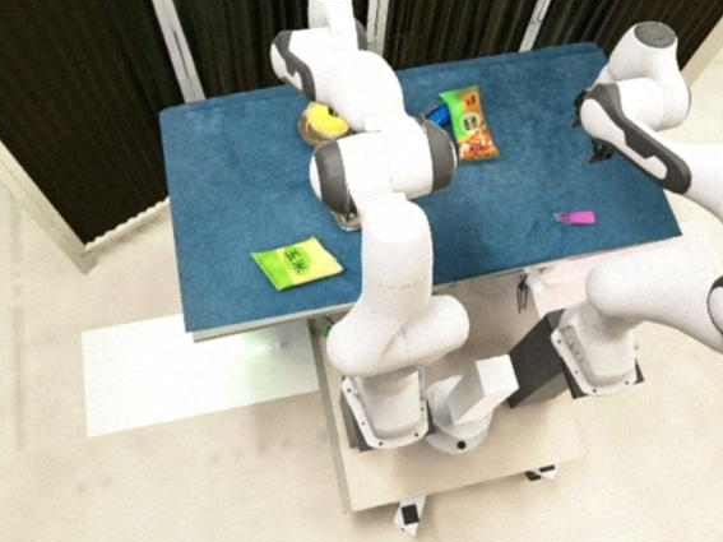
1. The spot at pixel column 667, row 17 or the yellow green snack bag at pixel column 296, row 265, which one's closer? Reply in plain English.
Going with the yellow green snack bag at pixel column 296, row 265.
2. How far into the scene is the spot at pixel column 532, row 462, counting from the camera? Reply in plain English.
6.4 ft.
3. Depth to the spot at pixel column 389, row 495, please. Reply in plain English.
Its depth is about 6.2 ft.
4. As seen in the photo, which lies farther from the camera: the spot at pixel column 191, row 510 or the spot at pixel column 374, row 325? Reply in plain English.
I think the spot at pixel column 191, row 510.
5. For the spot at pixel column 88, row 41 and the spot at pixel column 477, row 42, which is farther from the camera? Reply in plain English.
The spot at pixel column 477, row 42 is the farther one.
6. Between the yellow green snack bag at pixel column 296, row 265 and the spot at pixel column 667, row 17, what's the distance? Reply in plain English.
It's about 4.6 ft.
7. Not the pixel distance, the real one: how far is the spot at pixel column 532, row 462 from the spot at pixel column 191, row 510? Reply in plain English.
The distance is about 3.4 ft.
